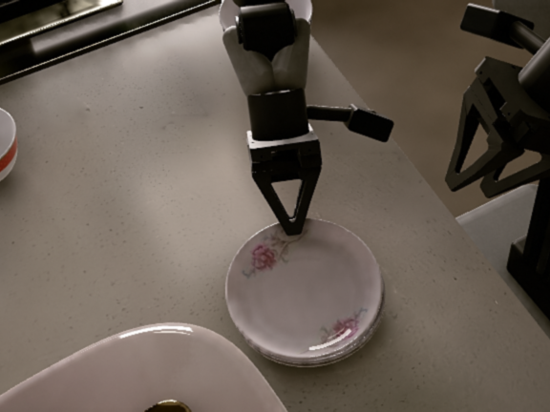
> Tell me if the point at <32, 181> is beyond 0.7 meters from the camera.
yes
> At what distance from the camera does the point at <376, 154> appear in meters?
1.009
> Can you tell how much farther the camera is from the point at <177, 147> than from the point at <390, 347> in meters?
0.190
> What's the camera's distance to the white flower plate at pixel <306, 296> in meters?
0.871
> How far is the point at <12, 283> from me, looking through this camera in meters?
0.943
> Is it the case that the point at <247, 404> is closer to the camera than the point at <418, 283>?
yes
